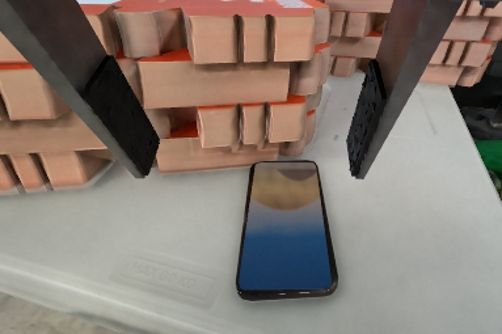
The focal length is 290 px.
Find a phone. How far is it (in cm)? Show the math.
Position in the image: (303, 240)
Edges: (241, 232), (328, 227)
Apparent size = √((328 - 241)² + (232 - 227)²) = 87 px
Actual size ≈ 8.3 cm
Depth = focal length · actual size / apparent size = 290 · 8.3 / 87 = 27.7 cm
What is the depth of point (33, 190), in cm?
32.1
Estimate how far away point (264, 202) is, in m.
0.302
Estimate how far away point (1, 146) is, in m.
0.289
